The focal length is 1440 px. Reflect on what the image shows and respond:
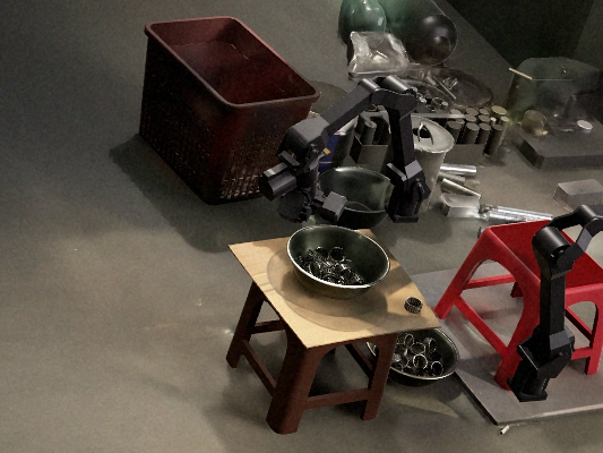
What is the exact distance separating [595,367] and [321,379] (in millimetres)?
672

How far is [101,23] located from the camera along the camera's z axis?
4.24 meters

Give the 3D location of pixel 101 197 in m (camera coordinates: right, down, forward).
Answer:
(-0.482, -0.069, 3.472)

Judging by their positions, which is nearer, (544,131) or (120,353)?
(120,353)

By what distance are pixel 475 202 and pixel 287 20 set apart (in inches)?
42.23

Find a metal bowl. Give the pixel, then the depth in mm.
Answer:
[300,241], 2933 mm

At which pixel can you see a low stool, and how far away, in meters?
(299, 386), 2.855 meters

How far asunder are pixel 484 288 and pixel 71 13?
1.55 meters

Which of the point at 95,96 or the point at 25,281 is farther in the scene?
the point at 95,96

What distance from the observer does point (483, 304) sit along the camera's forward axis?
3.46 metres

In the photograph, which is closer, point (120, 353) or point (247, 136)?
point (120, 353)

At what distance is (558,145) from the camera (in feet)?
13.72

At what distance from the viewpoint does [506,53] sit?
15.417ft

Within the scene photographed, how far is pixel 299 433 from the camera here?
2928 mm

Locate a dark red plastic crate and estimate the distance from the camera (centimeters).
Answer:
(190, 85), 349.4 centimeters

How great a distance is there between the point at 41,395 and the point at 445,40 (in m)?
2.01

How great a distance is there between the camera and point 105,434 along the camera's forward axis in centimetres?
279.1

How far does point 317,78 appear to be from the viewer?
427.1cm

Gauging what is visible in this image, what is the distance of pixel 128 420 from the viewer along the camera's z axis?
2.84m

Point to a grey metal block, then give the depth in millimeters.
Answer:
[587, 193], 3983 millimeters

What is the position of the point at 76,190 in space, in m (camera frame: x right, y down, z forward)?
(-0.541, -0.086, 3.471)
